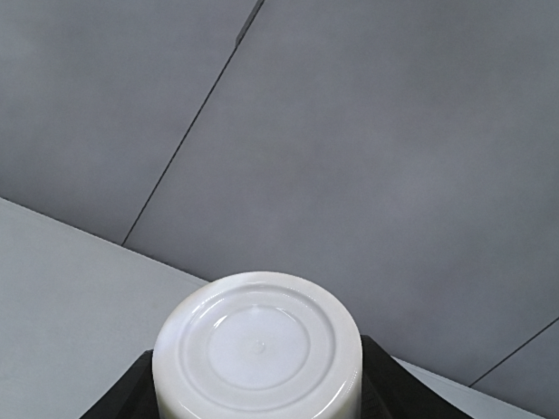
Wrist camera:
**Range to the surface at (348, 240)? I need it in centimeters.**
37.0 cm, roughly.

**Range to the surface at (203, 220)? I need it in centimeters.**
34.7 cm from the camera.

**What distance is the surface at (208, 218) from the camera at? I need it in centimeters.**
I'd say 34.7 cm.

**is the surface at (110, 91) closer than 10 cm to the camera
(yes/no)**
no

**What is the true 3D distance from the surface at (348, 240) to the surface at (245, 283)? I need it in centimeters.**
26.4 cm

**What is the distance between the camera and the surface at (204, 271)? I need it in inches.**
Its depth is about 14.8 in.

